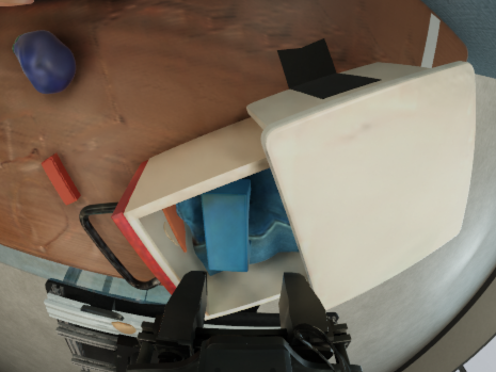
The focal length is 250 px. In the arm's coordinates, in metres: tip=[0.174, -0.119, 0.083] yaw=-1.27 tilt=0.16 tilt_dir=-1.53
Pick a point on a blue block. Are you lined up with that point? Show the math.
Blue block: at (235, 243)
Spot straight below the gripper: (237, 252)
Offset right in the picture ≈ -0.001 m
Offset up in the picture ≈ 0.007 m
Picture right, in the arm's axes = (cos(yaw), sin(yaw)) = (cos(-1.27), sin(-1.27)) = (0.296, -0.955)
Picture up, in the arm's axes = (-sin(yaw), cos(yaw)) = (0.955, 0.296)
Move = offset right × picture right + offset up × picture up = -0.001 × (0.296, -0.955) + 0.007 × (0.955, 0.296) = (0.006, 0.003) m
New position = tip + move = (0.174, -0.119) + (0.006, 0.003) = (0.180, -0.116) m
Distance to move = √(0.006² + 0.003²) = 0.007 m
Lined up (within 0.02 m)? 0.007 < 0.02, so yes
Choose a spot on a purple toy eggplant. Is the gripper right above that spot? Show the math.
Purple toy eggplant: at (44, 66)
Spot straight below the gripper: (237, 252)
Offset right in the picture ≈ -0.126 m
Offset up in the picture ≈ 0.132 m
Picture right, in the arm's axes = (cos(yaw), sin(yaw)) = (cos(-1.27), sin(-1.27)) = (0.296, -0.955)
Picture up, in the arm's axes = (-sin(yaw), cos(yaw)) = (0.955, 0.296)
Move = offset right × picture right + offset up × picture up = -0.126 × (0.296, -0.955) + 0.132 × (0.955, 0.296) = (0.089, 0.159) m
New position = tip + move = (0.174, -0.119) + (0.089, 0.159) = (0.263, 0.040) m
Distance to move = √(0.089² + 0.159²) = 0.182 m
Lined up (within 0.02 m)? 0.182 ≥ 0.02, so no
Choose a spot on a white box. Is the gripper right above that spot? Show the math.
White box: at (349, 212)
Spot straight below the gripper: (237, 252)
Offset right in the picture ≈ 0.059 m
Offset up in the picture ≈ 0.041 m
Picture right, in the arm's axes = (cos(yaw), sin(yaw)) = (cos(-1.27), sin(-1.27)) = (0.296, -0.955)
Picture up, in the arm's axes = (-sin(yaw), cos(yaw)) = (0.955, 0.296)
Move = offset right × picture right + offset up × picture up = 0.059 × (0.296, -0.955) + 0.041 × (0.955, 0.296) = (0.057, -0.044) m
New position = tip + move = (0.174, -0.119) + (0.057, -0.044) = (0.231, -0.163) m
Distance to move = √(0.057² + (-0.044)²) = 0.072 m
Lined up (within 0.02 m)? 0.072 ≥ 0.02, so no
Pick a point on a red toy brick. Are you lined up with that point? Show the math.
Red toy brick: at (59, 182)
Spot straight below the gripper: (237, 252)
Offset right in the picture ≈ -0.155 m
Offset up in the picture ≈ 0.033 m
Picture right, in the arm's axes = (cos(yaw), sin(yaw)) = (cos(-1.27), sin(-1.27)) = (0.296, -0.955)
Picture up, in the arm's axes = (-sin(yaw), cos(yaw)) = (0.955, 0.296)
Move = offset right × picture right + offset up × picture up = -0.155 × (0.296, -0.955) + 0.033 × (0.955, 0.296) = (-0.014, 0.158) m
New position = tip + move = (0.174, -0.119) + (-0.014, 0.158) = (0.160, 0.039) m
Distance to move = √((-0.014)² + 0.158²) = 0.159 m
Lined up (within 0.02 m)? 0.159 ≥ 0.02, so no
